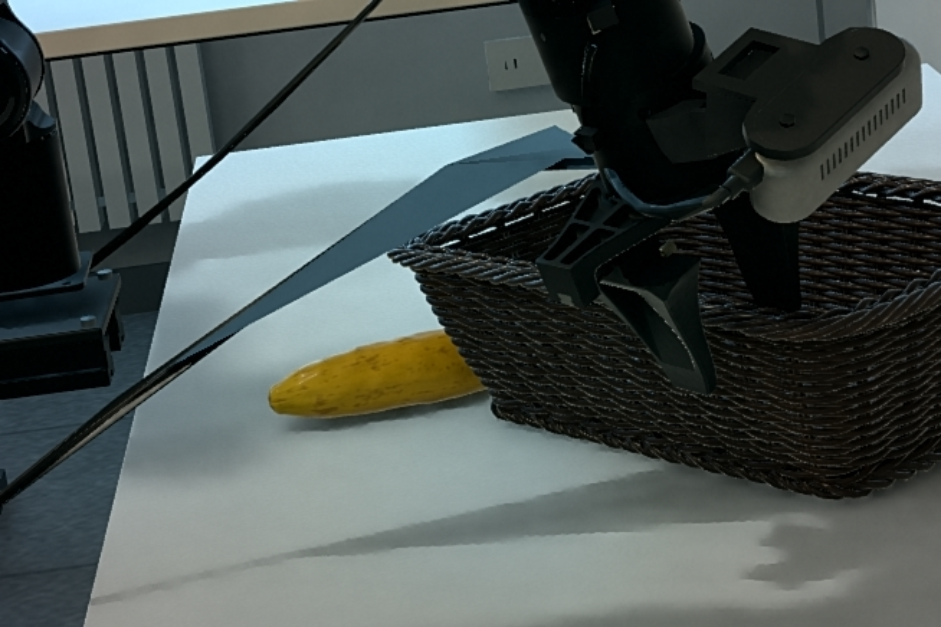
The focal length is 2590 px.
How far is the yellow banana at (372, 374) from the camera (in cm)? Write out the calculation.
Physical size ≈ 3.4 cm
Endpoints: (366, 344), (381, 411)
Apparent size = √((381 - 366)² + (411 - 344)²) = 69 px
Distance = focal length × physical size / apparent size = 2590 × 3.4 / 69 = 127.6 cm
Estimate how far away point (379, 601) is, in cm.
104.2
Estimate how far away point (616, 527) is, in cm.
109.1
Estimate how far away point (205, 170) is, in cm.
157.9
